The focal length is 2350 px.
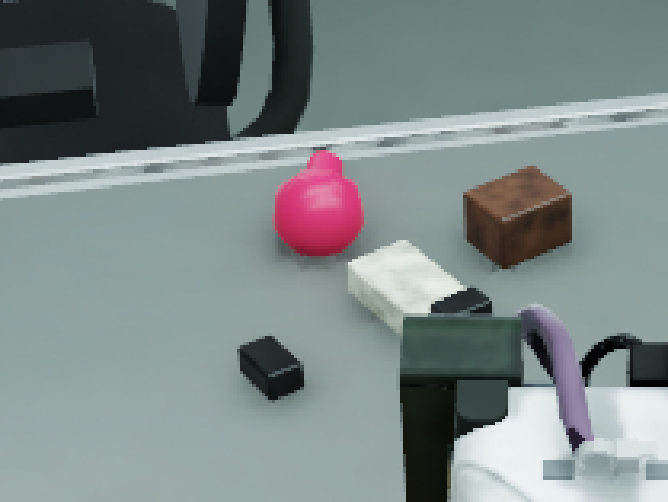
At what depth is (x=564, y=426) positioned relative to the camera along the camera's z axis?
486mm

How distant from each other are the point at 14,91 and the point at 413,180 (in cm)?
37.9

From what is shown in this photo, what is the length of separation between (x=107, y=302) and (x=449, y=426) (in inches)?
32.66

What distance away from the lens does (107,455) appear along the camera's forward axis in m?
1.217

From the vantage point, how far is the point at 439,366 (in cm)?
50.8

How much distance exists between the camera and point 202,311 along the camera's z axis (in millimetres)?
1318

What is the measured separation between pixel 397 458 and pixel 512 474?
71.3 cm

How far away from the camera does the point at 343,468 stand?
1.195 meters

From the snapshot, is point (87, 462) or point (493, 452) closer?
point (493, 452)

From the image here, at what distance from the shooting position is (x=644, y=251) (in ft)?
4.392

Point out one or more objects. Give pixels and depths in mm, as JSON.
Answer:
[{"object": "pink toy", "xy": [311, 196], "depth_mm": 1337}, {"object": "small brown block", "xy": [541, 212], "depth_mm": 1324}]

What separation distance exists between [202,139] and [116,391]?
0.776m

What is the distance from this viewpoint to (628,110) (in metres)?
1.474

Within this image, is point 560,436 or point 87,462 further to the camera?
point 87,462

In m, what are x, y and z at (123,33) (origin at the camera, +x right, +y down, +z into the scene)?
(-0.193, -0.200, 2.183)

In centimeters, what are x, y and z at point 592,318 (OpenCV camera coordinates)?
(14.2, 3.7, 128.8)

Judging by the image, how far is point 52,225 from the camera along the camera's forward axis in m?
1.401
